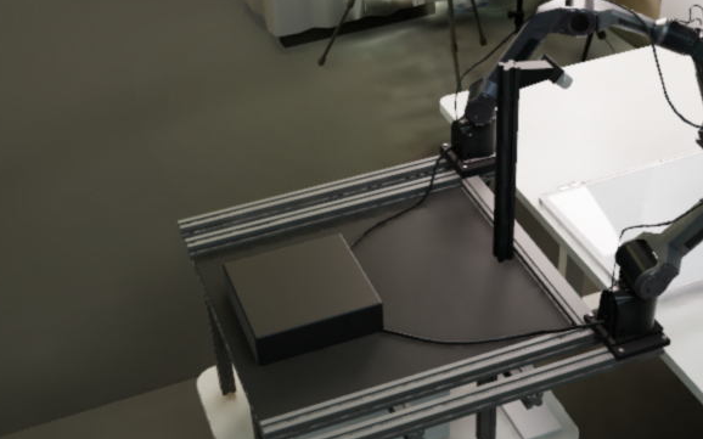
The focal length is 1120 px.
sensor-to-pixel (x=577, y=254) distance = 7 feet.
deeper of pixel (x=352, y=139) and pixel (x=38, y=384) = Pixel (x=352, y=139).
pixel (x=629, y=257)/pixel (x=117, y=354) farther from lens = Pixel (x=117, y=354).
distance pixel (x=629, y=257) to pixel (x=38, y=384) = 6 feet.
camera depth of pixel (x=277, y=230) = 8 feet.
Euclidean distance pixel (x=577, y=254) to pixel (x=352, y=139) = 6 feet.
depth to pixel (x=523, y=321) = 7 feet.
